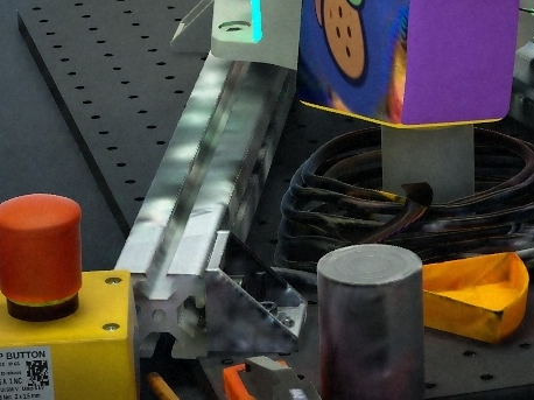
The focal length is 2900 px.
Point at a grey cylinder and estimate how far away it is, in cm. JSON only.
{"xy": [367, 285], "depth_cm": 116.8}
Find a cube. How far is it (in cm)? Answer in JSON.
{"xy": [434, 58], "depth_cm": 129.6}
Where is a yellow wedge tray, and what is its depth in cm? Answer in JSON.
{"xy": [468, 289], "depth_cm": 130.2}
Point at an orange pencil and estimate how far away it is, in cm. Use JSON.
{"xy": [161, 391], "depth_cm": 123.8}
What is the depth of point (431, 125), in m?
1.311
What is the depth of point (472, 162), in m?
1.359
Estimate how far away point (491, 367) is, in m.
1.237
